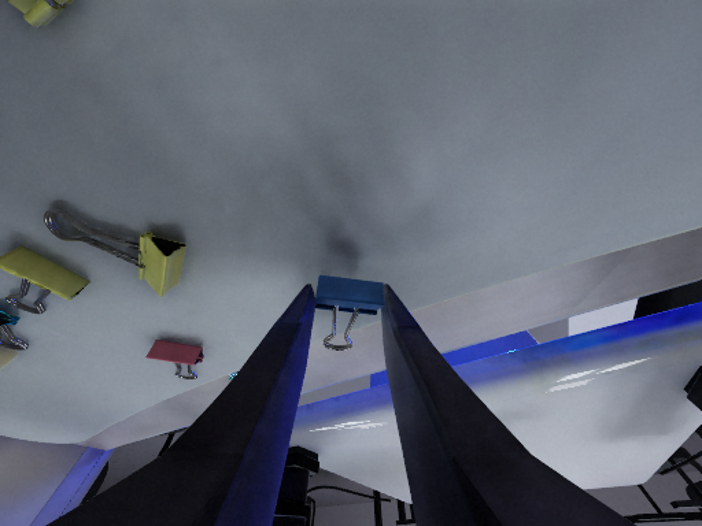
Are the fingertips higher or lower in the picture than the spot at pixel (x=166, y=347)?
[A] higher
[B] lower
A
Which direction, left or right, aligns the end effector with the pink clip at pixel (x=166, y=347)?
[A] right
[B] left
B
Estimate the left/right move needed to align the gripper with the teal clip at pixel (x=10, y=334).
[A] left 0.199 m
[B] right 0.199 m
A
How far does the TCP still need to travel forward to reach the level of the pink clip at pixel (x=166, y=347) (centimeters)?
0.6 cm
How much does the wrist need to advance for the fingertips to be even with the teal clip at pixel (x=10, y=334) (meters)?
0.008 m
